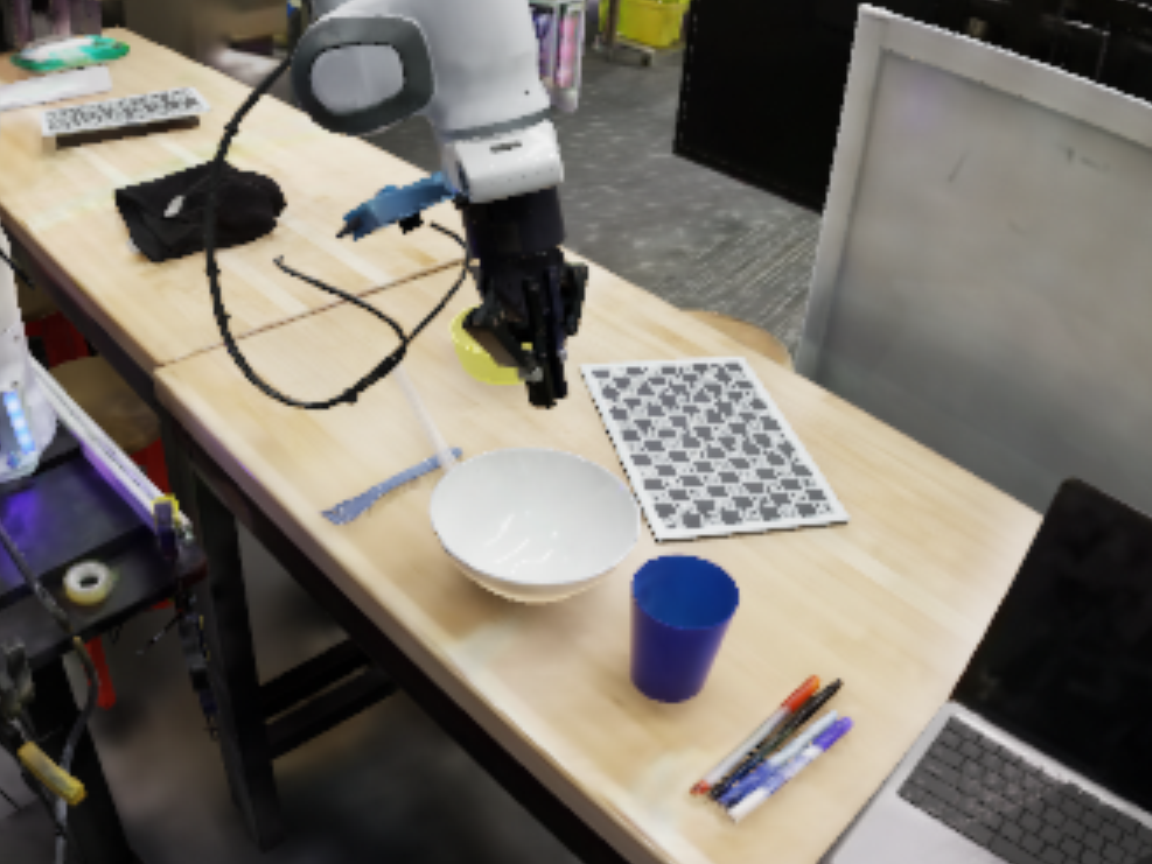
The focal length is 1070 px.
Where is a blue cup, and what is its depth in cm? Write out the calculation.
Position in the image: (667, 659)
Edge pixels: (680, 703), (686, 556)
Size in the image = √((686 − 680)² + (703 − 556)²) = 147 px
Actual size ≈ 11.6 cm
Depth = focal length × actual size / size in the image = 1070 × 11.6 / 147 = 84.4 cm
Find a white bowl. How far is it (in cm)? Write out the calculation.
Position in the image: (544, 508)
Edge pixels: (431, 524), (640, 524)
Size in the image = 640 − 431 = 209 px
Actual size ≈ 17.6 cm
Depth = focal length × actual size / size in the image = 1070 × 17.6 / 209 = 90.1 cm
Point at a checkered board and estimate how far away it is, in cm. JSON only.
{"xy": [751, 477], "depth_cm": 106.1}
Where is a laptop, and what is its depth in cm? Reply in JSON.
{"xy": [1059, 844], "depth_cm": 68.8}
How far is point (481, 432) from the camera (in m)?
1.107
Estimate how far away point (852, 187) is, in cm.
126.3
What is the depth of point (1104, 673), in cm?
75.2
